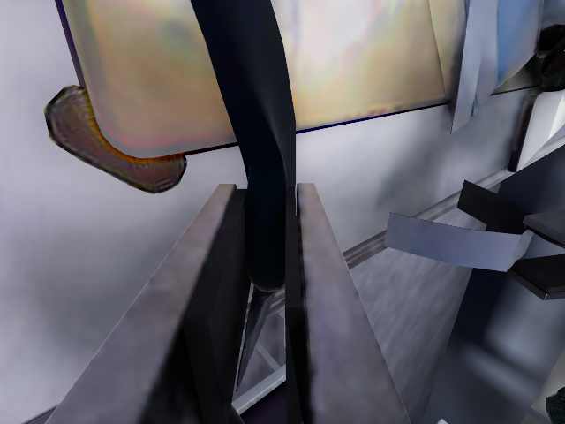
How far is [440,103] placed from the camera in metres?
0.200

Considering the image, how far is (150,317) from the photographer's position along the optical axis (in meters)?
0.035

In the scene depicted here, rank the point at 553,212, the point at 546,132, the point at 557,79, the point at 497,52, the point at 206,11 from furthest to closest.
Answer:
the point at 546,132 > the point at 557,79 > the point at 497,52 > the point at 553,212 > the point at 206,11

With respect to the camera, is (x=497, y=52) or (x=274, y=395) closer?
(x=497, y=52)

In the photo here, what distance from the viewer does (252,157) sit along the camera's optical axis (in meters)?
0.069

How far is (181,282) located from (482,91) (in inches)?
9.26

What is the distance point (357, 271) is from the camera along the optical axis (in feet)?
5.732

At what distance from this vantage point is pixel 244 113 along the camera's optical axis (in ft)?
0.219

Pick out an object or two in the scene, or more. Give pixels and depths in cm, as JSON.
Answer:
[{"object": "black fabric panel", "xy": [264, 93], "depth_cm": 8.0}]

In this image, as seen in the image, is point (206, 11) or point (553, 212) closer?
point (206, 11)

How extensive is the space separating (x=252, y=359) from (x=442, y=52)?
1.484m

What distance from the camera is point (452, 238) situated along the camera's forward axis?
157 mm

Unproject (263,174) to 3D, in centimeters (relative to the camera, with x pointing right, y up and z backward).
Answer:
(-0.4, 0.8, -6.5)

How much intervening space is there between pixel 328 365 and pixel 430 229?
0.151 meters

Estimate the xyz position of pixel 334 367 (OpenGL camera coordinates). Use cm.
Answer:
(0.5, -1.5, -2.9)

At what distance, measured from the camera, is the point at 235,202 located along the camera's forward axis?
0.209 ft

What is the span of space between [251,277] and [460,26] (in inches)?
7.09

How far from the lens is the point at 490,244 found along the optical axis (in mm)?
153
